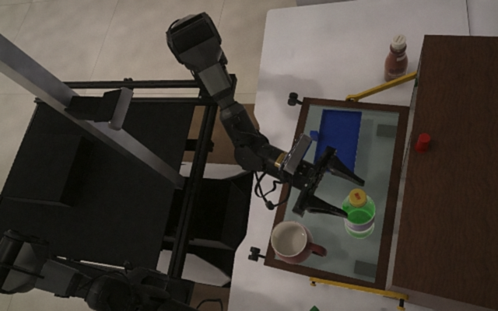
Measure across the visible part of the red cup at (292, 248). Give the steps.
Physical size ≈ 8.7 cm
Edge pixels: (281, 259), (310, 232)
Size in the image = sqrt((310 - 281)^2 + (259 - 232)^2) = 40 px
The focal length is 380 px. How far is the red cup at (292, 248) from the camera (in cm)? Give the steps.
Depth = focal length * physical size / size in the image = 380 * 8.7 / 40 = 82.6 cm
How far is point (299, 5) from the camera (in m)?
1.288
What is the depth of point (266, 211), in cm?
101.6
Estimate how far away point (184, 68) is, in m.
2.218
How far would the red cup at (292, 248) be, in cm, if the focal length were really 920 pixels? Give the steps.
Depth = focal length * physical size / size in the image = 920 * 8.7 / 40 = 200.1 cm
